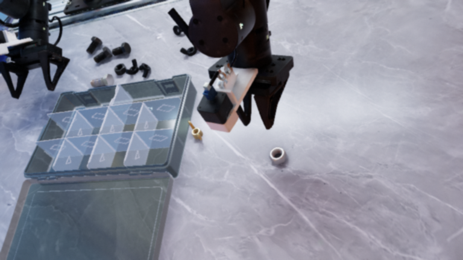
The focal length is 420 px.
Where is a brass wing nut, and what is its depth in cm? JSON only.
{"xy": [198, 132], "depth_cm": 72.7}
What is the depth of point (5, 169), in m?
0.865
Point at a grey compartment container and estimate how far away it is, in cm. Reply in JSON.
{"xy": [108, 189], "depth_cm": 70.6}
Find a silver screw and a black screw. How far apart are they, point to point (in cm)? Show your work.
Silver screw: at (102, 80), depth ≈ 90.2 cm
Black screw: at (121, 50), depth ≈ 94.7 cm
Offset in the image plane ≈ 8.0 cm
Depth offset = 94.7 - 90.2 = 4.5 cm
Distance = √(offset in the image plane² + depth offset²) = √(8.0² + 4.5²) = 9.2 cm
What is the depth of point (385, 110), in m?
0.641
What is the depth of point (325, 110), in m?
0.679
